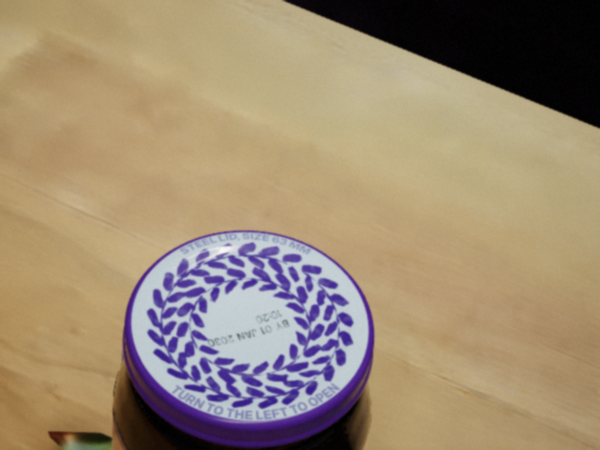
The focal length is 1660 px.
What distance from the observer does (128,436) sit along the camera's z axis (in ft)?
1.446

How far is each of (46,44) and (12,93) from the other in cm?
3.1

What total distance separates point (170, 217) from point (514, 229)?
132 millimetres

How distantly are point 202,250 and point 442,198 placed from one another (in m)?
0.216

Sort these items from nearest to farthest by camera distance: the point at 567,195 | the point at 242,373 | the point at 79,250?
the point at 242,373
the point at 79,250
the point at 567,195

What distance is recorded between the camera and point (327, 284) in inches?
17.41

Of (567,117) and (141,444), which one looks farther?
(567,117)

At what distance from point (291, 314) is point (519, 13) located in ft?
1.894

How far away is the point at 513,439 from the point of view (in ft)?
1.878

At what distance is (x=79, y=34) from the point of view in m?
0.688

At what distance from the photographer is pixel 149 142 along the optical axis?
651mm

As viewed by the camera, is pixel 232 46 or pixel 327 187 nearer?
pixel 327 187

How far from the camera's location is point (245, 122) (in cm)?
66.2

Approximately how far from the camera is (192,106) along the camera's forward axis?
2.185ft

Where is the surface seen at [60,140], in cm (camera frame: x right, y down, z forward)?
(-9.4, -3.3, 64.7)

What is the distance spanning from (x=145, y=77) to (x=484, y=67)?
38.9 centimetres

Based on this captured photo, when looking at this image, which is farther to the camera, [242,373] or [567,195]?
[567,195]

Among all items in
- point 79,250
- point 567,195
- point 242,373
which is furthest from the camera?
point 567,195

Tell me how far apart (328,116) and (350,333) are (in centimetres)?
24.8

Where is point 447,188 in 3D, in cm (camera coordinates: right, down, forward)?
(5.8, -1.4, 64.8)

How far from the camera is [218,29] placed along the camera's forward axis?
69.7cm

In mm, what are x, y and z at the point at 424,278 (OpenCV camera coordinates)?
(46, 20, 617)

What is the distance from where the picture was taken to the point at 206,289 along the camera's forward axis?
43.9 centimetres
